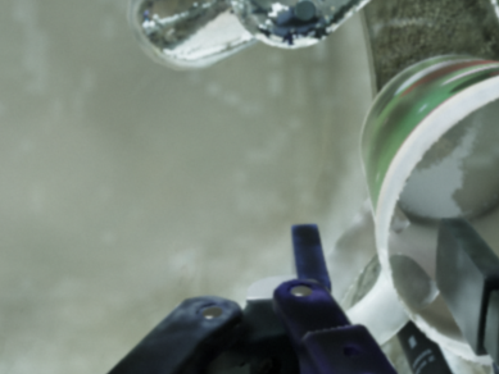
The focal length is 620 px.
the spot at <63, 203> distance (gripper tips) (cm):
30.0
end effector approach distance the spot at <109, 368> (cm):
17.9
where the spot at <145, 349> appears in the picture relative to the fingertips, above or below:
below
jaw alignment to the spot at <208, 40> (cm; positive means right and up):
-4.9, 5.4
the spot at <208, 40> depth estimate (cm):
18.2
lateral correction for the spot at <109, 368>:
left
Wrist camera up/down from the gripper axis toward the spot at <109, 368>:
down
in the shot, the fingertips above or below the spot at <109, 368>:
above
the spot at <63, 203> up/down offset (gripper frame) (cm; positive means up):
-7.1
